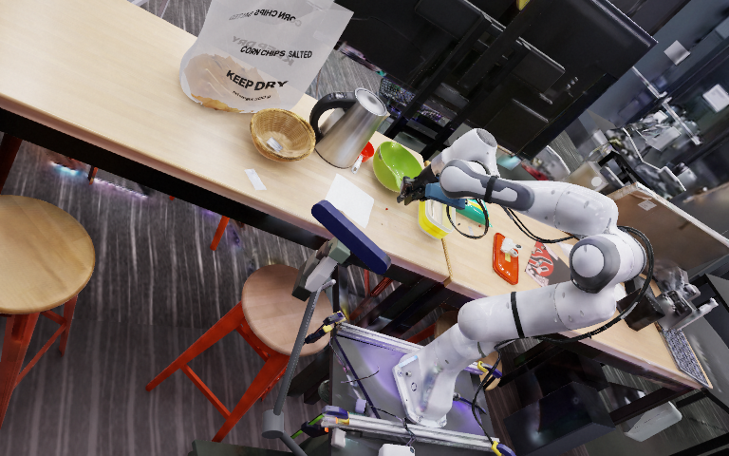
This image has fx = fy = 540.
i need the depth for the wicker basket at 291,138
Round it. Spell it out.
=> One hundred fifty-eight centimetres.
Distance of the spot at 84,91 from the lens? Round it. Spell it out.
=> One hundred twenty-seven centimetres.
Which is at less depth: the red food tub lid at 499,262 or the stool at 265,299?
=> The stool.
